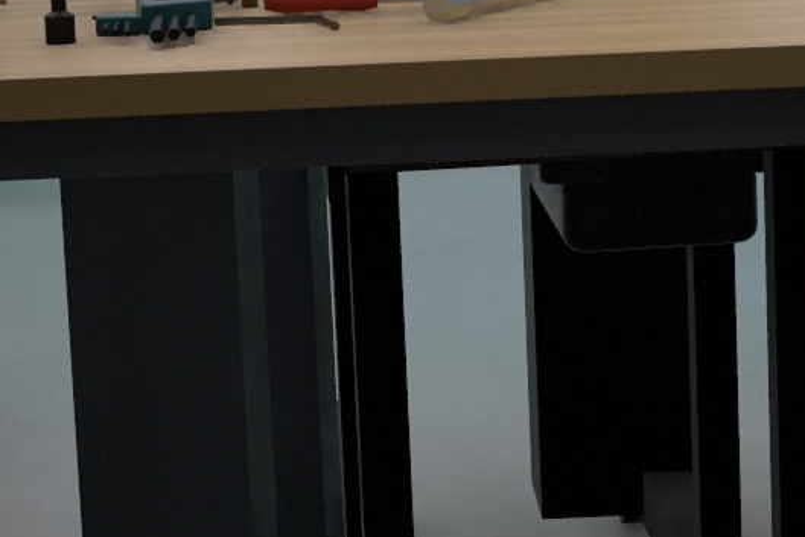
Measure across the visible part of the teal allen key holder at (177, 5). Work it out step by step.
Physical span: about 7.8 cm
Edge pixels: (96, 22), (214, 8)
Apparent span = sqrt((214 - 96)^2 + (22 - 8)^2) = 119 px
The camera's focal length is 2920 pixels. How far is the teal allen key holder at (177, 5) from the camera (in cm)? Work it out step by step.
Distance from the camera = focal length * physical span / apparent span = 2920 * 7.8 / 119 = 191.4 cm
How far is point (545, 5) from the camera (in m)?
2.014
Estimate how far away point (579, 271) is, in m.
3.091
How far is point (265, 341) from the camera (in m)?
2.500
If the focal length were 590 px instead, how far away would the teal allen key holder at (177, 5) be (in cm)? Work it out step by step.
Distance from the camera = focal length * physical span / apparent span = 590 * 7.8 / 119 = 38.7 cm
